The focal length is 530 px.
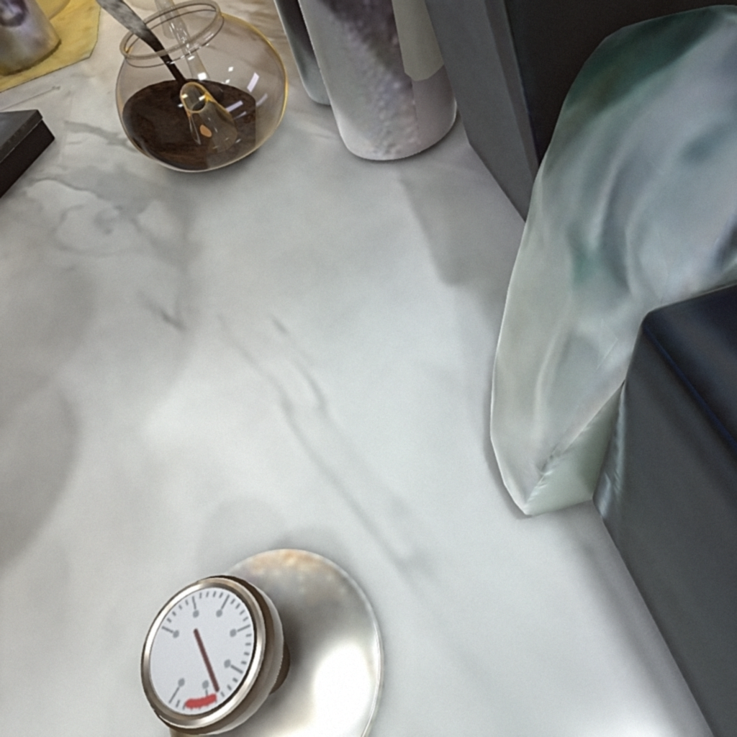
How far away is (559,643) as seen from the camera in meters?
0.16

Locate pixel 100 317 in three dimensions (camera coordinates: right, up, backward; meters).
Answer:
(-0.146, 0.028, -0.289)

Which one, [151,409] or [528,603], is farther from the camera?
[151,409]

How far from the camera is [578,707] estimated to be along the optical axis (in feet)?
0.48

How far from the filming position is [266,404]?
0.23 meters

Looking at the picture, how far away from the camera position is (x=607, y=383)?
12.1cm

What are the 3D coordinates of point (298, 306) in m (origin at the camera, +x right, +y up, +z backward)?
(-0.034, 0.030, -0.258)

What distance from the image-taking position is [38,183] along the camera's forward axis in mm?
393

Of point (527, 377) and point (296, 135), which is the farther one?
point (296, 135)

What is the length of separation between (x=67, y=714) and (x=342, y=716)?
0.322 feet

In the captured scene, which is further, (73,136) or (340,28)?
(73,136)

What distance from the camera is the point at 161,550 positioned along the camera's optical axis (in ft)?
0.67

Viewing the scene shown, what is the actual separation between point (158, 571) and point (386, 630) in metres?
0.09

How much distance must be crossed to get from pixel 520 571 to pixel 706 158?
0.414ft

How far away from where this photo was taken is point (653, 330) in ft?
0.31

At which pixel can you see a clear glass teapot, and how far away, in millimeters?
(232, 87), 302 millimeters

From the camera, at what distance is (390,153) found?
296 millimetres

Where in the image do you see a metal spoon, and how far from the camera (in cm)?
[127,17], 26.9 cm

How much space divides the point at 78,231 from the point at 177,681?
0.30m
